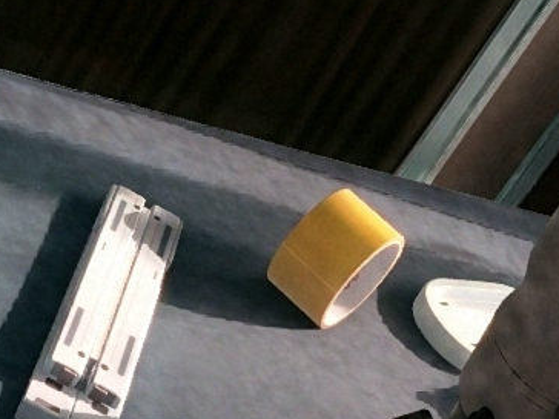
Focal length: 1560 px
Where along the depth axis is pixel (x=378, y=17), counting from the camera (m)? 1.45 metres.
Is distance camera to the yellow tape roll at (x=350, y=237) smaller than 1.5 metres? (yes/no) Yes.
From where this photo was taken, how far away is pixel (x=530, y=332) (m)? 0.77 metres.
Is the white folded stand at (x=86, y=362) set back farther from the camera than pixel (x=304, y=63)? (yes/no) No.
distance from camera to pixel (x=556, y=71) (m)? 1.77 metres.
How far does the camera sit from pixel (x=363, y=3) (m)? 1.43 metres.
